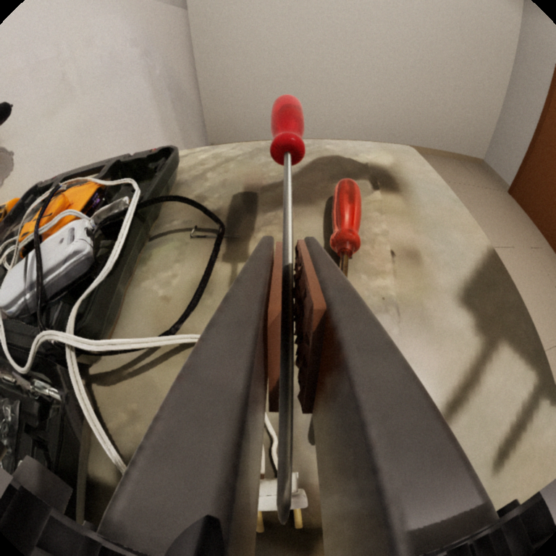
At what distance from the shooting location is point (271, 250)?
0.068 m

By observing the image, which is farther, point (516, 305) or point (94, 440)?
point (516, 305)

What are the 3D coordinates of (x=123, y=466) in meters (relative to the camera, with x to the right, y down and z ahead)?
(-0.086, 0.105, 0.099)

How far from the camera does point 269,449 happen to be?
0.409 ft

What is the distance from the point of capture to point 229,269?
0.673 ft

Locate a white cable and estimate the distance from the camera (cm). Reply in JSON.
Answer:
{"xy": [64, 337], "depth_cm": 10.2}

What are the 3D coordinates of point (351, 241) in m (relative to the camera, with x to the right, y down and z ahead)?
(0.056, -0.028, 0.192)

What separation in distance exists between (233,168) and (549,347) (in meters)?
1.830

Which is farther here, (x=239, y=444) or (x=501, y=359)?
(x=501, y=359)

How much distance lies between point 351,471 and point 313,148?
38.4 centimetres

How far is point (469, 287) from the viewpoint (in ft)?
0.608

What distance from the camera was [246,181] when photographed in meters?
0.286

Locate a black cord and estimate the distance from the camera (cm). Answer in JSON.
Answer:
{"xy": [216, 249], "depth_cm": 21.4}

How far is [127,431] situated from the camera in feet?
0.417

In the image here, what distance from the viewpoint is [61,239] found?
0.170 meters

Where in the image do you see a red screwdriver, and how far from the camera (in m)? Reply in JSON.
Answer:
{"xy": [293, 148], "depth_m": 0.134}

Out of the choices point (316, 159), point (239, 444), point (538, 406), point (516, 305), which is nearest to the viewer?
point (239, 444)

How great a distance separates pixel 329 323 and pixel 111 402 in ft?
0.580

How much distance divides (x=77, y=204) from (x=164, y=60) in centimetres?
140.4

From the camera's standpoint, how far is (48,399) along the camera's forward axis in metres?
0.125
